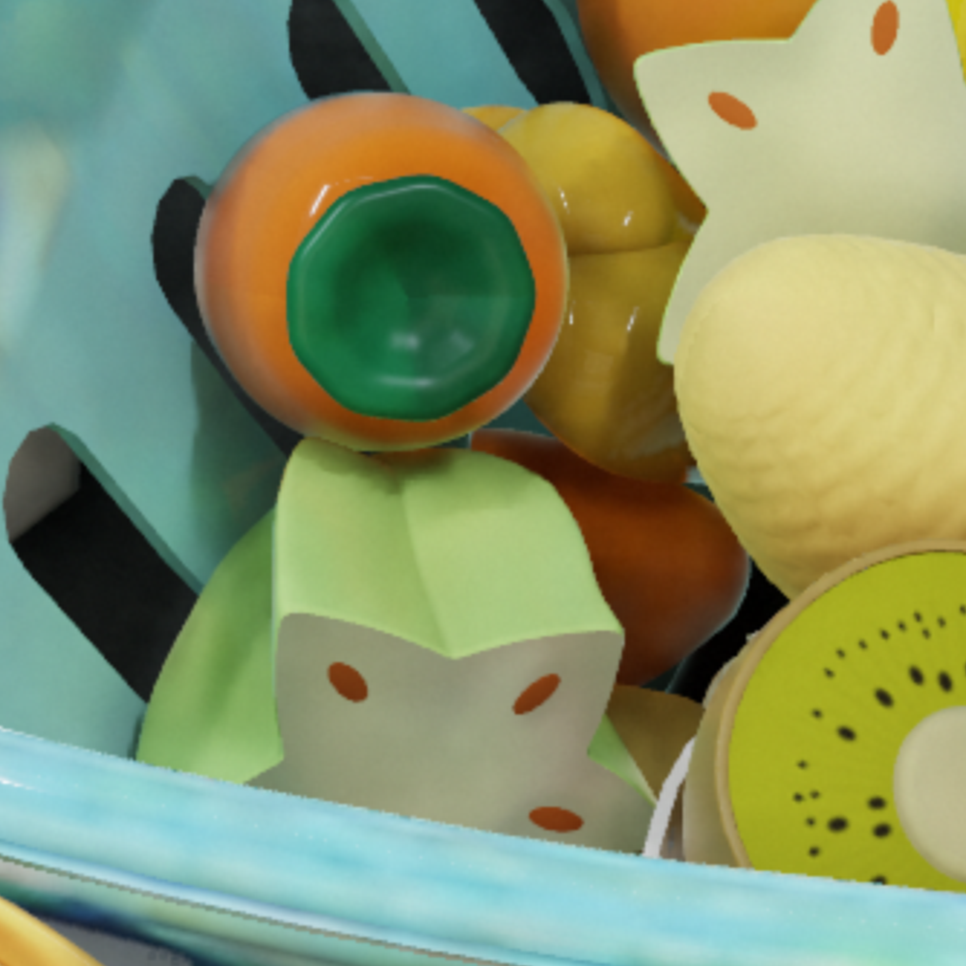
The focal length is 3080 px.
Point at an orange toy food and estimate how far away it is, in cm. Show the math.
Position in the image: (391, 328)
Endpoints: (193, 271), (569, 271)
Size in pixels = 569 − 193 = 376 px
Real size ≈ 3.7 cm
Depth = focal length × real size ÷ size in pixels = 3080 × 3.7 ÷ 376 = 30.3 cm
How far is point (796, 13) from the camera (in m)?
0.348
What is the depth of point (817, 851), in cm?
24.6
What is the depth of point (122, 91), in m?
0.292
